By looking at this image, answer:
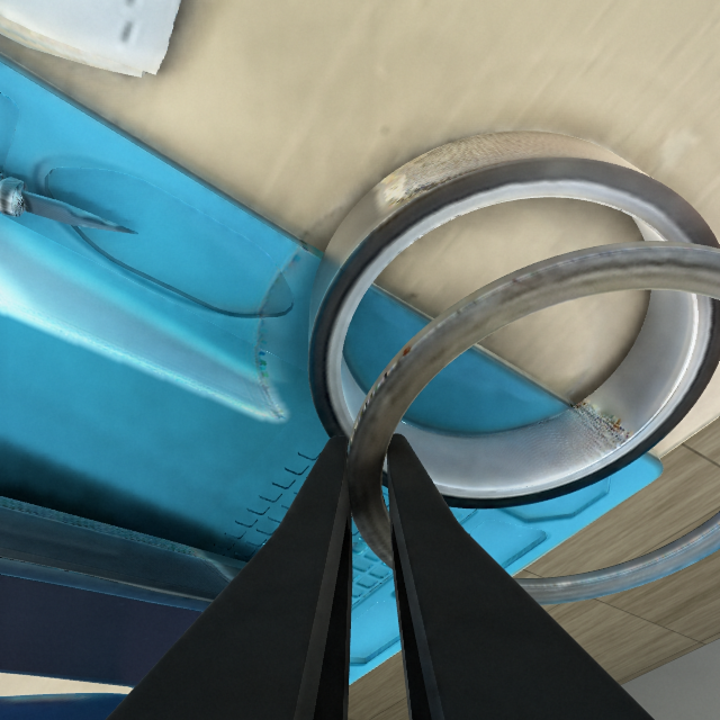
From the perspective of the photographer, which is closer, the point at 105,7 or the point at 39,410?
the point at 105,7

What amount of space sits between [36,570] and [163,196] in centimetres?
10.5

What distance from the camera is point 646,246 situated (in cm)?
8.1

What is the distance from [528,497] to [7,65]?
15.1 cm

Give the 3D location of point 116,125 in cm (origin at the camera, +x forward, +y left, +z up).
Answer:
(11.7, 5.0, 4.8)

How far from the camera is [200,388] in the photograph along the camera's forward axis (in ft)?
0.517

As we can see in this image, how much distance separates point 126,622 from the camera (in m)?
0.180

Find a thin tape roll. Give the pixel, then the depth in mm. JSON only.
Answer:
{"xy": [632, 262], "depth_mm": 82}

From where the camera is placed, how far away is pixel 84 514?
191 millimetres

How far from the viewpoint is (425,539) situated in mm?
71

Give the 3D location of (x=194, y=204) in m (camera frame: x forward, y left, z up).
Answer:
(0.124, 0.036, 0.034)

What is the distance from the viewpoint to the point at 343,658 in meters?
0.090

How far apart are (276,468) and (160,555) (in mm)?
43

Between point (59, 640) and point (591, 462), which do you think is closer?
point (591, 462)

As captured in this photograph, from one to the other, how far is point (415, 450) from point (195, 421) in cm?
6.4

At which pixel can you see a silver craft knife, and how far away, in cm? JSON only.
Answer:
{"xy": [18, 189], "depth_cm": 11.6}

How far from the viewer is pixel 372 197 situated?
0.119 metres

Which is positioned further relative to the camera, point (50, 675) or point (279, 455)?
point (50, 675)

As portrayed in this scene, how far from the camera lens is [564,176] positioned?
0.103 meters
